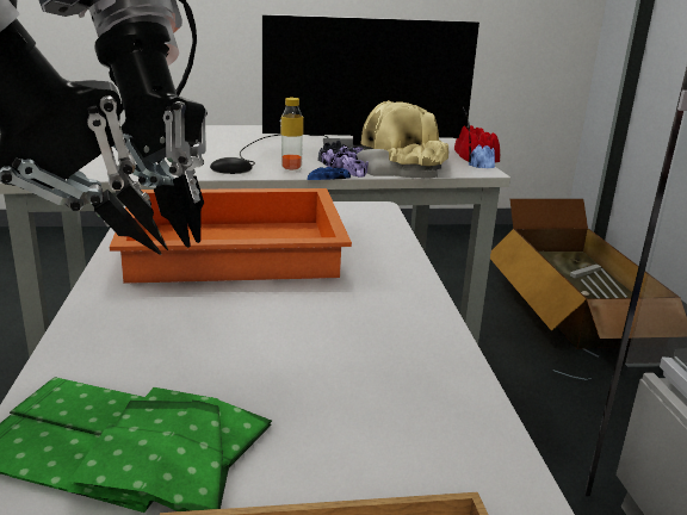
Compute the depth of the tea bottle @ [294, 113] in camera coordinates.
It's roughly 1.59m from the lens.

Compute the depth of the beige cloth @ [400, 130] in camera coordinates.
It's roughly 1.66m from the lens.

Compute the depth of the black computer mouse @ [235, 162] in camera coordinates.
It's roughly 1.60m from the lens.

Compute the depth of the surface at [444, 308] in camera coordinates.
It's roughly 1.04m from the lens.

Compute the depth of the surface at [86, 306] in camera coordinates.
It's roughly 0.99m from the lens.

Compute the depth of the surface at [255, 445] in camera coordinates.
It's roughly 0.72m from the lens.

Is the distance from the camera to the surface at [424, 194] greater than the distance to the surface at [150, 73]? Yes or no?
Yes.

